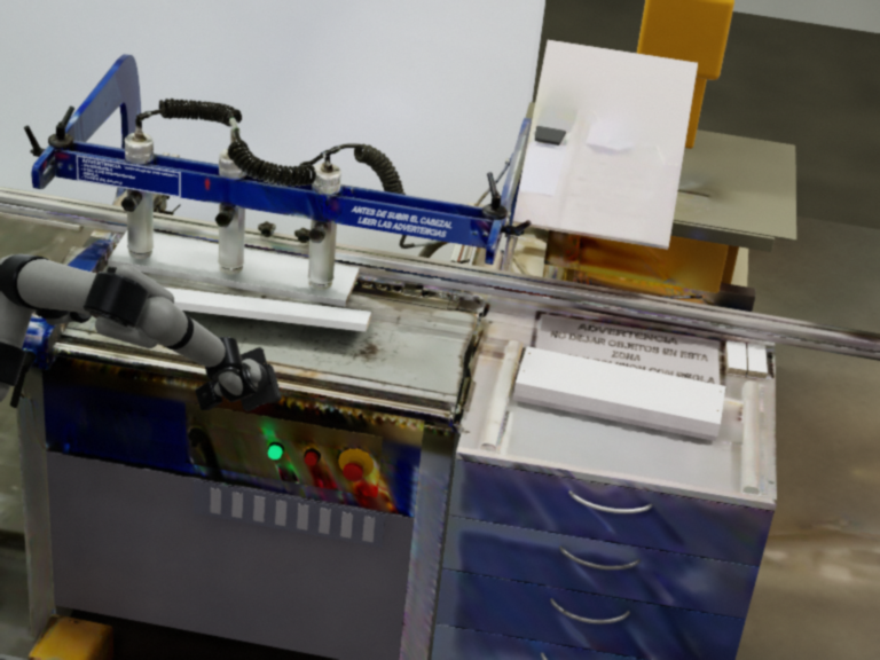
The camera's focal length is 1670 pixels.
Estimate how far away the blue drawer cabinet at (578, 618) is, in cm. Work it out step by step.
Physical size ≈ 59.9 cm
Edge pixels: (438, 595), (738, 645)
Size in the image = √((738 − 438)² + (645 − 595)²) = 304 px
Depth = focal length × physical size / size in the image = 1670 × 59.9 / 304 = 329.1 cm
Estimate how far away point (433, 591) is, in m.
3.486
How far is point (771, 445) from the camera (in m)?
3.236
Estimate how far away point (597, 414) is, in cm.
325.5
